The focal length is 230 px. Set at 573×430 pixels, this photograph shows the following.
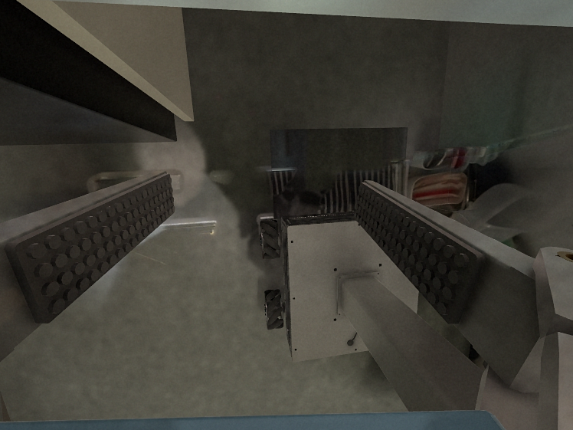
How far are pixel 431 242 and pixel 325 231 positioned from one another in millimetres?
806

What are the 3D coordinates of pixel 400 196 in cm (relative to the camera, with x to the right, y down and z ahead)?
(4.5, -0.7, 9.2)

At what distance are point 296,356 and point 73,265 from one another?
3.478 feet

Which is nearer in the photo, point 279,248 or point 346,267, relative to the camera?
point 346,267

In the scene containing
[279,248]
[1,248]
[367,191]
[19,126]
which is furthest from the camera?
[279,248]

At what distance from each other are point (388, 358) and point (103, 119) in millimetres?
897

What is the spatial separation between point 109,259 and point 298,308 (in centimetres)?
91.5

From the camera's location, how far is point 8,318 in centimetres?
4.5

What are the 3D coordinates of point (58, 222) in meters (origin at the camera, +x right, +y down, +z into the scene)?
(-0.054, 0.002, 0.054)

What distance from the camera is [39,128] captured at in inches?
22.86

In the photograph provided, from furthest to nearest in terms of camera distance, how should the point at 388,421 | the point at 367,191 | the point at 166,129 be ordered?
the point at 166,129 > the point at 367,191 > the point at 388,421

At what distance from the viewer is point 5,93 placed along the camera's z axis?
0.328 metres

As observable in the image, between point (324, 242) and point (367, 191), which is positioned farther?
point (324, 242)

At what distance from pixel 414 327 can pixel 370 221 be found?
2.218 ft

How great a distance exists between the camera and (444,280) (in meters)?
0.060

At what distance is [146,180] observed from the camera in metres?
0.094

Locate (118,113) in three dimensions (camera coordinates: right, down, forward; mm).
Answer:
(-384, -234, 528)

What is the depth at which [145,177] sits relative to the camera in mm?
97

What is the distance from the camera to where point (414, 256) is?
0.236 ft

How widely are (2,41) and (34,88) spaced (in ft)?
0.178

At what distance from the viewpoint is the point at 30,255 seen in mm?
46

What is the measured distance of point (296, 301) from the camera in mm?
900

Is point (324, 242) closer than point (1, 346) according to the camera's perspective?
No
